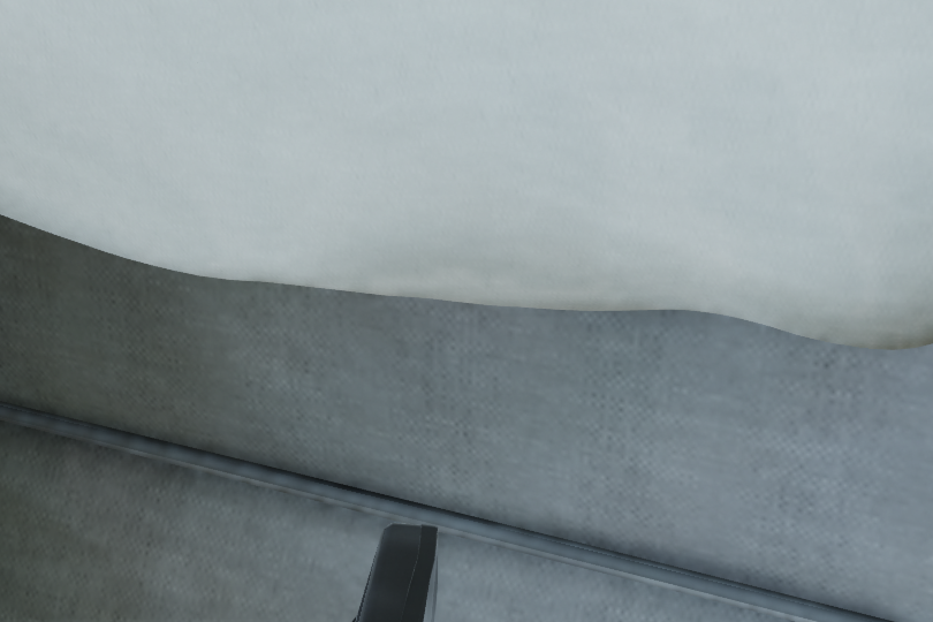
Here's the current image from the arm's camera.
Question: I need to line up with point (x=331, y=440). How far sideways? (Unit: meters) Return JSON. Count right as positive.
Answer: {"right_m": -0.084}

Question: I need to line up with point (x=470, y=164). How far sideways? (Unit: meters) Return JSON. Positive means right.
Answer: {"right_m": -0.040}

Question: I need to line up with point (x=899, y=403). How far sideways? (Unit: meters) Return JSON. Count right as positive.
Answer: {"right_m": 0.041}

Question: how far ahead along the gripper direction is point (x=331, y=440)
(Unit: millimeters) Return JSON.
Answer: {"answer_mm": 148}

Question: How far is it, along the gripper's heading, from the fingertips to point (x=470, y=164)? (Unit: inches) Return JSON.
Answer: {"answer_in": 0.4}

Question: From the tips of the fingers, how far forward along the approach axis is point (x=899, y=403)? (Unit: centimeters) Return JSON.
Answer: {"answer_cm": 9.5}

